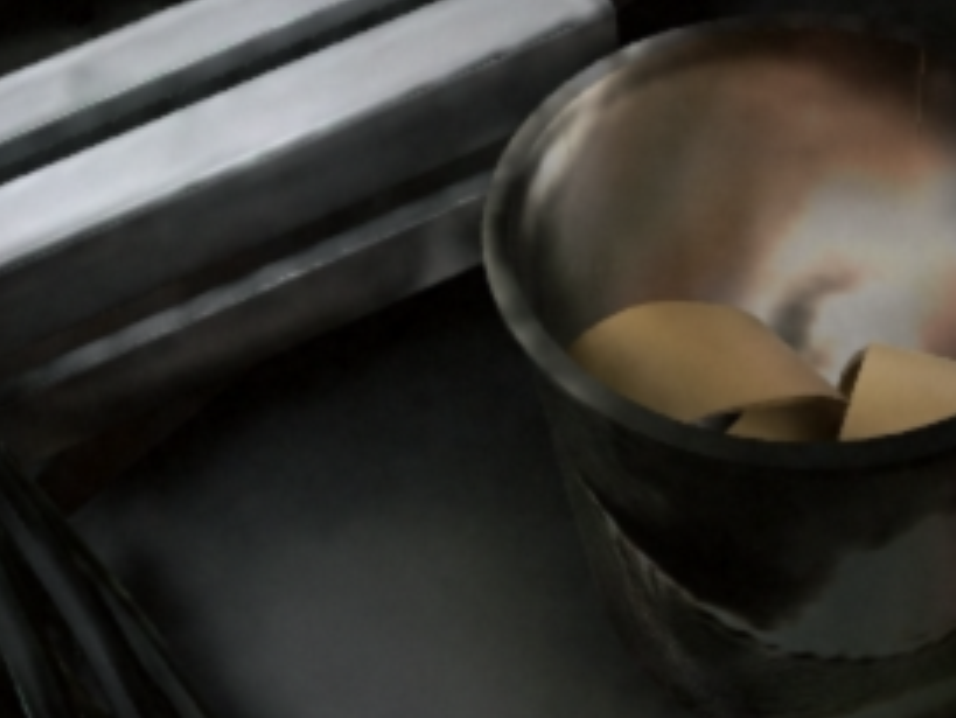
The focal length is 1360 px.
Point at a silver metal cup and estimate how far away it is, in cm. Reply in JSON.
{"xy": [887, 565], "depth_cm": 12.8}
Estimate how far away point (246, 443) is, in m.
0.21
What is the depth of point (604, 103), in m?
0.15
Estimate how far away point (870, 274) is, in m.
0.17
